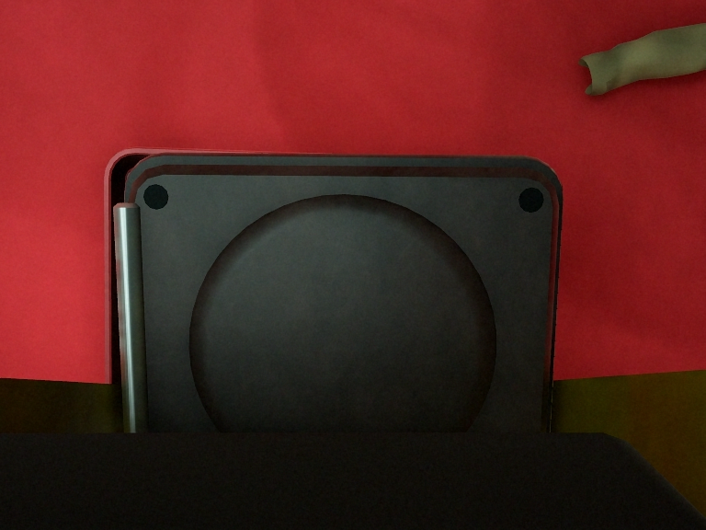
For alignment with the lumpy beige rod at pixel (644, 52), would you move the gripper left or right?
right
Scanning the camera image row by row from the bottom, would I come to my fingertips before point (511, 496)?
no
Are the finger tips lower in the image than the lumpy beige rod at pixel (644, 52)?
yes
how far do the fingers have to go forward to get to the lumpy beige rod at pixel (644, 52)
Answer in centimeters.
3.7
